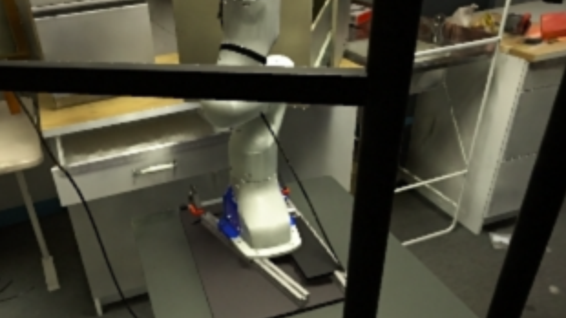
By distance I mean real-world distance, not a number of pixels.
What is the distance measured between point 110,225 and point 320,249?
1020 mm

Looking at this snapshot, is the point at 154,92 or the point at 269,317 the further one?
the point at 269,317

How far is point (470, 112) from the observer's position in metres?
2.432

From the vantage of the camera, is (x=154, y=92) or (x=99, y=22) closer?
(x=154, y=92)

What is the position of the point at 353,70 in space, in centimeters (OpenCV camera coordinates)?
(5.3, -6.8, 39.6)

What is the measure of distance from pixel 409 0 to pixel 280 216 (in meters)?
0.775

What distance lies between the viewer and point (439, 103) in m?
2.611

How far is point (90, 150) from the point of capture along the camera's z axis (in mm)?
1676

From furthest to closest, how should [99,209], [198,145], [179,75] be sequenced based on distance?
1. [99,209]
2. [198,145]
3. [179,75]

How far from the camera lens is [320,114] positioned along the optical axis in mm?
2014

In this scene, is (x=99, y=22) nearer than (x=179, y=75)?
No

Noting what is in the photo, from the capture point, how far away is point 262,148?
105.5 cm

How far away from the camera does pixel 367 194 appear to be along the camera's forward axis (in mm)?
426

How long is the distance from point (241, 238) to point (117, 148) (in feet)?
2.598

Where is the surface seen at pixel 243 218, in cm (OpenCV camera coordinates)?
(-8.9, 13.3, 108.1)

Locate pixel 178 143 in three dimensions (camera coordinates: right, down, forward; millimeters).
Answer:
(-325, -49, 1479)

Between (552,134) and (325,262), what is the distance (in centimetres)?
63.5

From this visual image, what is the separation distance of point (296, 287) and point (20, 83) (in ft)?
2.288

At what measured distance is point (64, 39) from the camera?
157.3 centimetres

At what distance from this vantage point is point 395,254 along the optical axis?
1.145 meters

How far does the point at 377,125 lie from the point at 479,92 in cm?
214.0

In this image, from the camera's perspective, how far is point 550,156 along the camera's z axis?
19.71 inches

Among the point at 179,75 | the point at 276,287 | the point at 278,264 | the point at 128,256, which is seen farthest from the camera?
the point at 128,256
